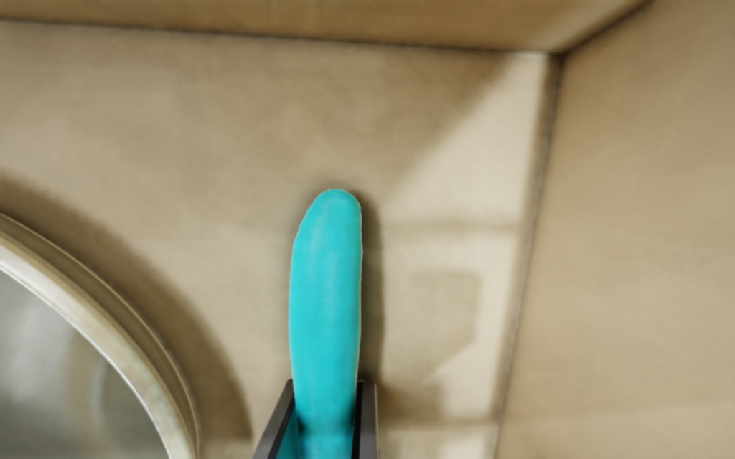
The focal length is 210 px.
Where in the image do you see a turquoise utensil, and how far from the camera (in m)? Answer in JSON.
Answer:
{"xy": [319, 249], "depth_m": 0.052}

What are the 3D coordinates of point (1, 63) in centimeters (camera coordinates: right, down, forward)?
(-8.6, -3.9, 5.0)

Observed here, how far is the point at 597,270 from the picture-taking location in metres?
0.052

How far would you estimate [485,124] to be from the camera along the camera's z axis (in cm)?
6.2

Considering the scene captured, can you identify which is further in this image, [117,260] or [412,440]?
[412,440]

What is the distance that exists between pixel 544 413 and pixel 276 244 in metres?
0.098

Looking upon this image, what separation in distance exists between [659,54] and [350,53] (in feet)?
0.208

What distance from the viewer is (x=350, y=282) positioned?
5.5 cm

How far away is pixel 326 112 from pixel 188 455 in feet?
0.343

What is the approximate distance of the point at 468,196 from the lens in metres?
0.066

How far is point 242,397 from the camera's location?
7.5 centimetres

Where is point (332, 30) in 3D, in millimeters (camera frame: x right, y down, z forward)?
(-8, -48, 51)

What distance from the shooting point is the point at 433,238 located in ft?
0.223

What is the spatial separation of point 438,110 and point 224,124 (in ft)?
0.192

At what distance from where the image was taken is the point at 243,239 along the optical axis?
6.3cm

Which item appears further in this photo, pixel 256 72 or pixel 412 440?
pixel 412 440

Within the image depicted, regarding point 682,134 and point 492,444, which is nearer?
point 682,134

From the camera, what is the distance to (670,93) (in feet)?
0.130
